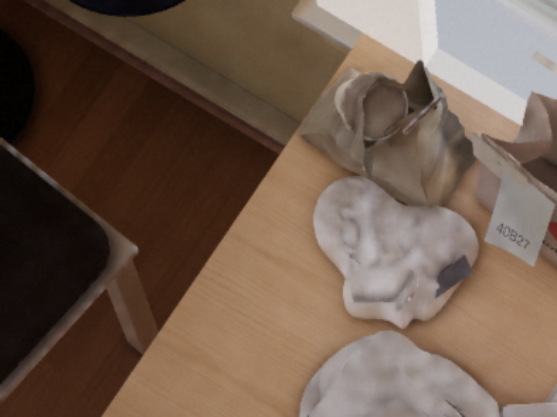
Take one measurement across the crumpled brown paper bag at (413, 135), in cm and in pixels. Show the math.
True size ≈ 19.9 cm
Opposite edges: (336, 83), (466, 170)
Size in pixels = √((466 − 336)² + (170 − 83)²) = 156 px
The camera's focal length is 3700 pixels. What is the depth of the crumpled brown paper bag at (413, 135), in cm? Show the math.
Depth = focal length × true size / size in pixels = 3700 × 19.9 / 156 = 472.0 cm
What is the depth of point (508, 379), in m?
4.625
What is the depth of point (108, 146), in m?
5.512
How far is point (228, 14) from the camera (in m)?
5.183
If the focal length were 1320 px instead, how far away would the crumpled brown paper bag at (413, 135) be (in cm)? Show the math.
Depth = focal length × true size / size in pixels = 1320 × 19.9 / 156 = 168.4 cm
